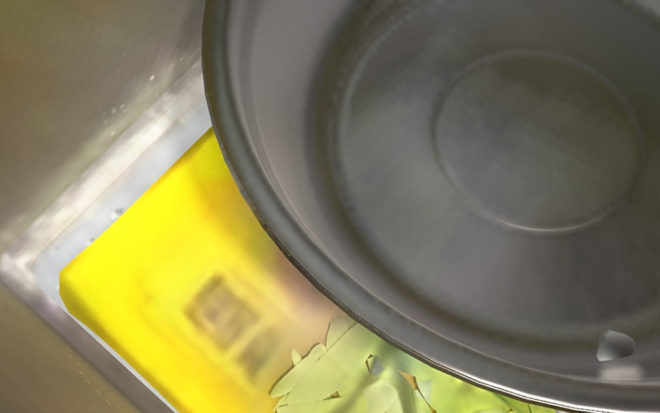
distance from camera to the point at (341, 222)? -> The range from the camera to the point at (341, 222) is 26.8 cm.
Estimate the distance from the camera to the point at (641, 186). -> In this image, the depth of the point at (641, 186) is roughly 27.4 cm.
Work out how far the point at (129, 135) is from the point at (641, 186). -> A string stretched from the point at (129, 135) to the point at (641, 186) would measure 19.6 cm.
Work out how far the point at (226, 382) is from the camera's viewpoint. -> From the lens, the point at (226, 382) is about 25.8 cm away.
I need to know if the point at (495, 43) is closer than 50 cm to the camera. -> yes
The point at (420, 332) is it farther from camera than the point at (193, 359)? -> no
